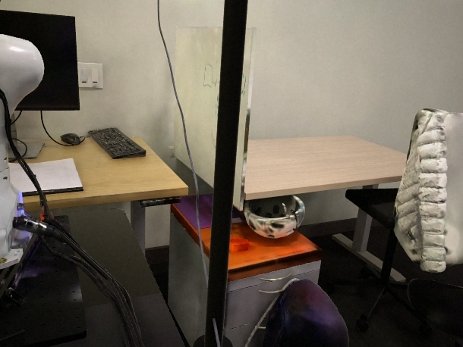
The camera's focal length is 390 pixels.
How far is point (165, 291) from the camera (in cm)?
200.5
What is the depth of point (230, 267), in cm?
126.0
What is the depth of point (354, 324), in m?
1.871
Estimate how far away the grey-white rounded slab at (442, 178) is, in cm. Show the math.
Actual span ~ 57.9 cm
Edges: (428, 271), (453, 112)
Apparent span = sqrt((453 - 428)**2 + (271 - 112)**2) = 161 px
Depth = focal length * actual span / apparent span = 390 * 57.9 / 161 = 140.3 cm
